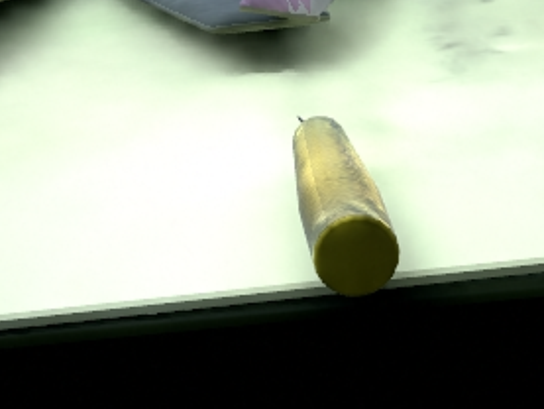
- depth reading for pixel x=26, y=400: 21.6 in
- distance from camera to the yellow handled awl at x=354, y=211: 20.8 in
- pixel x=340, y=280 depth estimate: 20.9 in
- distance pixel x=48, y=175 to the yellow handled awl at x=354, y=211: 4.4 in
